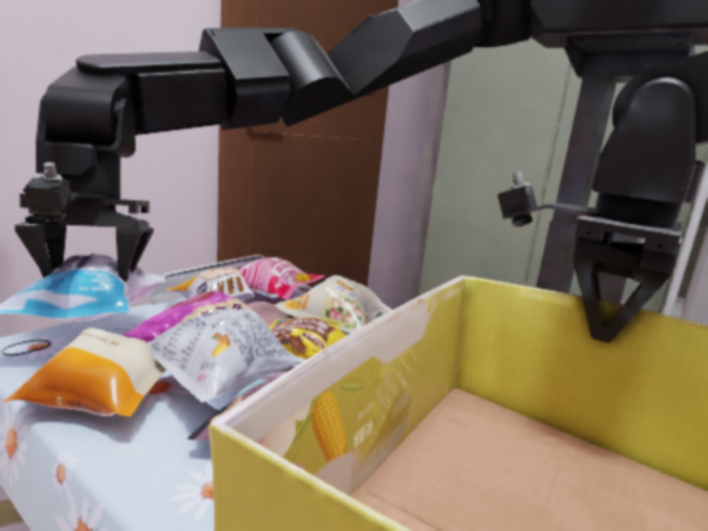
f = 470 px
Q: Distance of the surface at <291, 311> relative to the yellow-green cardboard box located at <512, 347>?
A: around 26.0 centimeters
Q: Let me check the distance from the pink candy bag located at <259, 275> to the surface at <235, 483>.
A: around 48.4 centimeters
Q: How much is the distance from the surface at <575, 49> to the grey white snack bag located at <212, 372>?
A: around 71.7 centimeters
